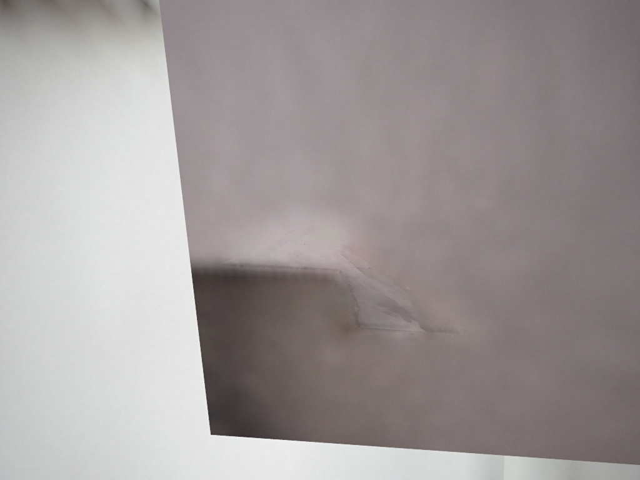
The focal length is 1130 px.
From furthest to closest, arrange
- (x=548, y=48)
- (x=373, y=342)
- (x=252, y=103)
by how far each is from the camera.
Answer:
(x=373, y=342)
(x=252, y=103)
(x=548, y=48)

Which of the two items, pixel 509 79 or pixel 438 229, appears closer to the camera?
pixel 509 79

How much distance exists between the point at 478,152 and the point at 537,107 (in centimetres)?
24.1

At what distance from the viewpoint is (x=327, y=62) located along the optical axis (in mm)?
3584

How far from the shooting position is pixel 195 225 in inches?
155.90

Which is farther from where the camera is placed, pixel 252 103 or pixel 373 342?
pixel 373 342

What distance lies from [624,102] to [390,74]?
2.385 ft

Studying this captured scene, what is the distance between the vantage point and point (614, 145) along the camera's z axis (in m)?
3.558

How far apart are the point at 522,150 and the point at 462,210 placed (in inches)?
11.44

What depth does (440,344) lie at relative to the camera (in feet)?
13.218

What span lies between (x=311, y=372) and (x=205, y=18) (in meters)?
1.379

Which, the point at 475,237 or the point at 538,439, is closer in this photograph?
the point at 475,237

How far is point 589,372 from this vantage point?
156.78 inches

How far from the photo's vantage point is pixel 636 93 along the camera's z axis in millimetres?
3464

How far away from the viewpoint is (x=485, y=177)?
145.05 inches

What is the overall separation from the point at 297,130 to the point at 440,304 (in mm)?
802

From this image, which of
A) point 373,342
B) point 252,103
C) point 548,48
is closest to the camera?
point 548,48

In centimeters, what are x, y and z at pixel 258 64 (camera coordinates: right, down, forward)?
(-19.7, -56.4, 362.5)

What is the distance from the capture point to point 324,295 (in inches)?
157.88

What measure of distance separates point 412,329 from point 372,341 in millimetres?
158

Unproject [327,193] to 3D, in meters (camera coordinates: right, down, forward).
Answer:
(0.026, -0.157, 3.810)

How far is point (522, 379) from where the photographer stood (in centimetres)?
404.2

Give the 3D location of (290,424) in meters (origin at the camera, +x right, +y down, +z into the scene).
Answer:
(-0.113, 0.706, 4.321)
